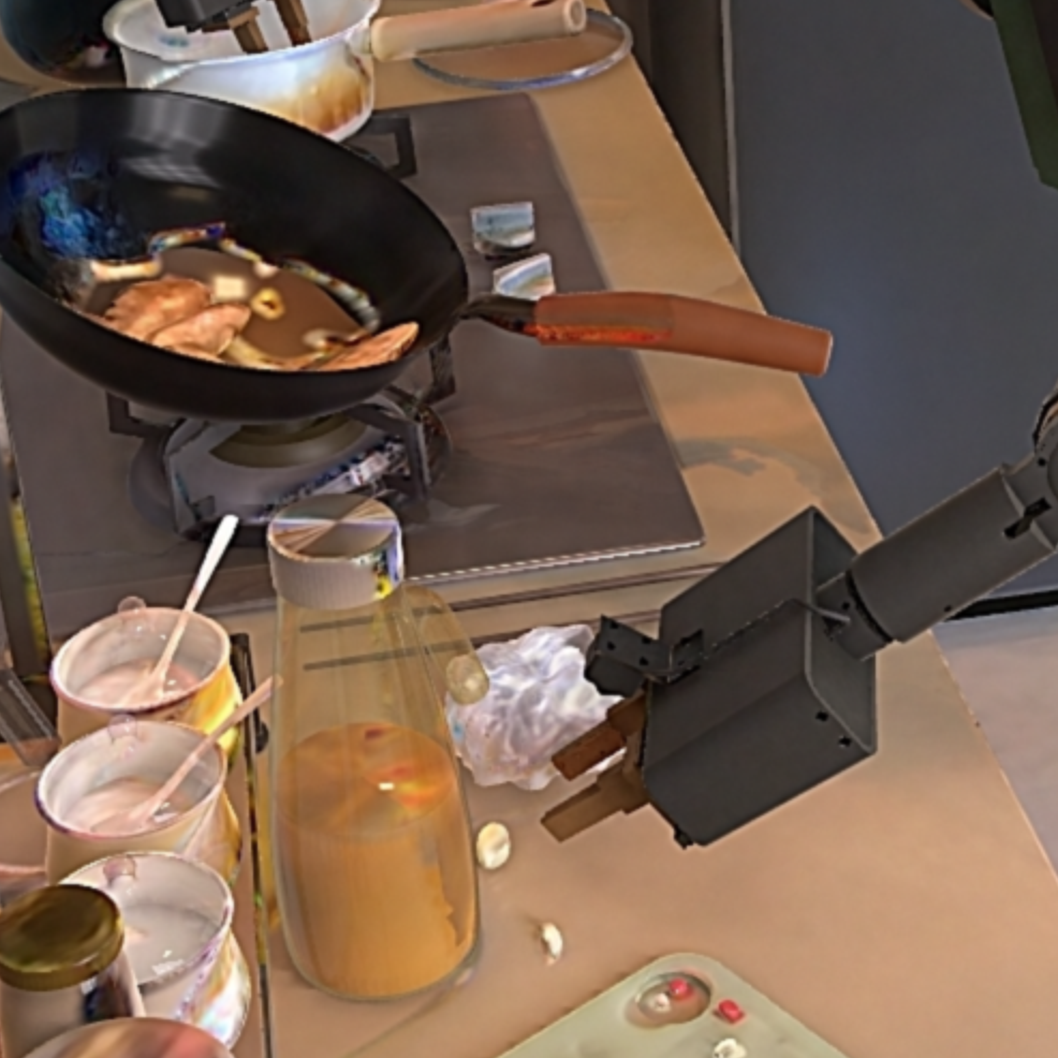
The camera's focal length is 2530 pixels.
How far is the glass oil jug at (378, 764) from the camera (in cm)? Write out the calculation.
Physical size ~ 21.7 cm
Opposite edges: (376, 500), (380, 999)
Apparent size = sqrt((380 - 376)**2 + (999 - 500)**2) = 499 px
Depth = focal length * physical size / apparent size = 2530 * 21.7 / 499 = 110.0 cm
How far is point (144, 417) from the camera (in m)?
1.558
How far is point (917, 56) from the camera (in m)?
2.436
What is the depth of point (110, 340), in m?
1.323
